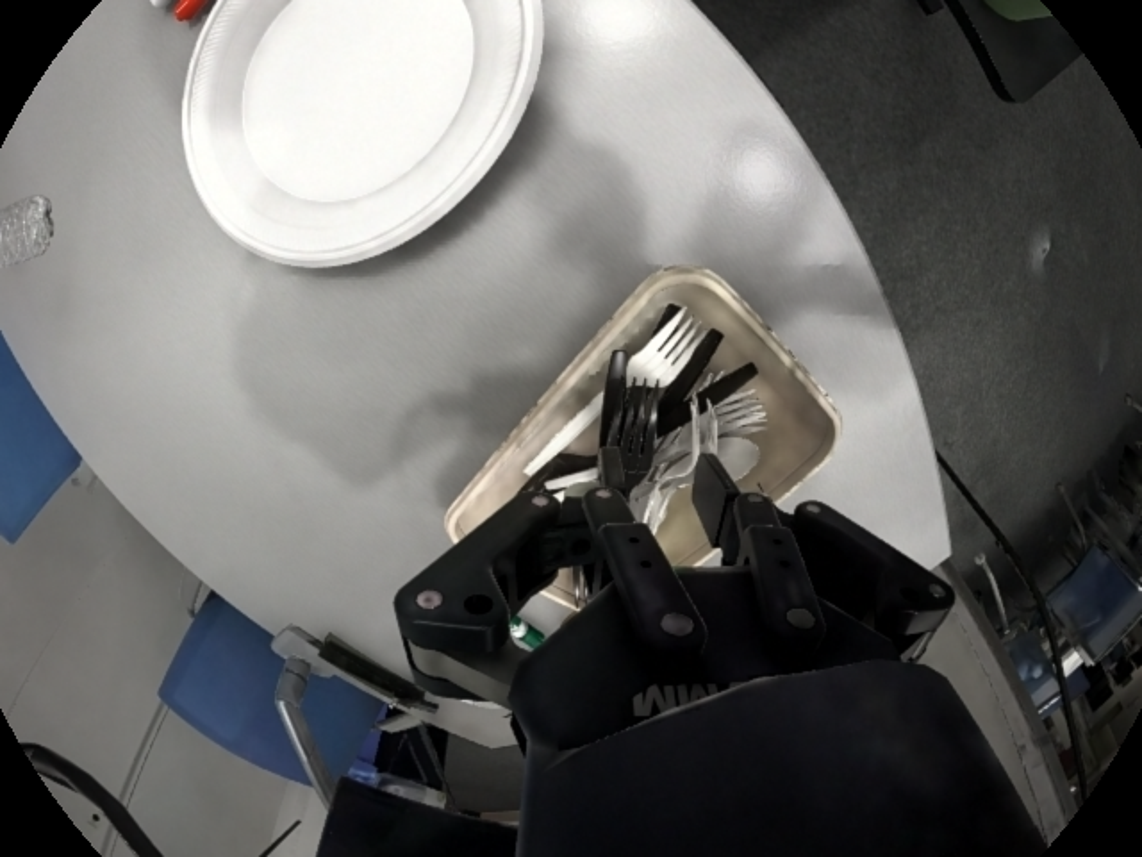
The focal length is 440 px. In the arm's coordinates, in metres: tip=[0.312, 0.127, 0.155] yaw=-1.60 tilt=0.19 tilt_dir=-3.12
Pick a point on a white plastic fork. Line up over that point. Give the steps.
White plastic fork: pixel (666, 372)
Spot straight below the gripper: (634, 380)
Offset right in the image ≈ 0.016 m
Offset up in the image ≈ 0.010 m
Image right, in the arm's axes = (cos(yaw), sin(yaw)) = (cos(-1.60), sin(-1.60)) = (-0.029, -1.000)
Image up, in the arm's axes = (-sin(yaw), cos(yaw)) = (1.000, -0.029)
Move = offset right × image right + offset up × image up = 0.016 × (-0.029, -1.000) + 0.010 × (1.000, -0.029) = (0.010, -0.016) m
Goal = tip + move = (0.312, 0.127) + (0.010, -0.016) = (0.322, 0.111) m
Length of the move = √(0.010² + (-0.016)²) = 0.019 m
Lined up already (within 0.02 m)? 0.019 < 0.02, so yes
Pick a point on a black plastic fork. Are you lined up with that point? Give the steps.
Black plastic fork: pixel (639, 465)
Spot straight below the gripper: (634, 380)
Offset right in the image ≈ 0.004 m
Offset up in the image ≈ -0.037 m
Image right, in the arm's axes = (cos(yaw), sin(yaw)) = (cos(-1.60), sin(-1.60)) = (-0.029, -1.000)
Image up, in the arm's axes = (-sin(yaw), cos(yaw)) = (1.000, -0.029)
Move = offset right × image right + offset up × image up = 0.004 × (-0.029, -1.000) + (-0.037) × (1.000, -0.029) = (-0.037, -0.003) m
Goal = tip + move = (0.312, 0.127) + (-0.037, -0.003) = (0.275, 0.124) m
Length of the move = √((-0.037)² + (-0.003)²) = 0.037 m
Lined up (within 0.02 m)? 0.037 ≥ 0.02, so no
